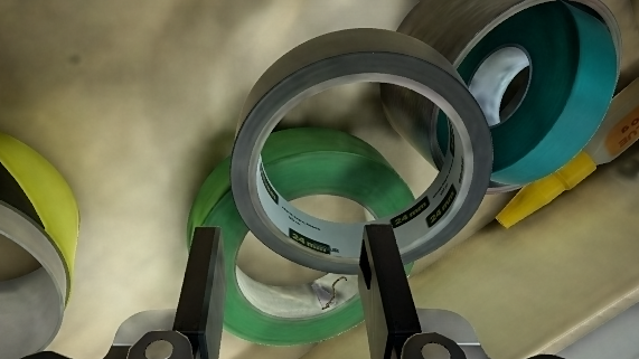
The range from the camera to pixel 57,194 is 206 mm.
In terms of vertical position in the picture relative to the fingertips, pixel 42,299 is further down.
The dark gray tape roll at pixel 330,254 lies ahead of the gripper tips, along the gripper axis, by 53 mm.
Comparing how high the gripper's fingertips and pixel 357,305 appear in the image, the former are higher.
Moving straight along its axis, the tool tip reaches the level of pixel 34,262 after 79 mm.
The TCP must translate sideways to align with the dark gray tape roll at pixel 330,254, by 18 mm to the right.
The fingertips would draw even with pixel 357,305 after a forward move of 89 mm.
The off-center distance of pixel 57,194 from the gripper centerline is 94 mm to the left.
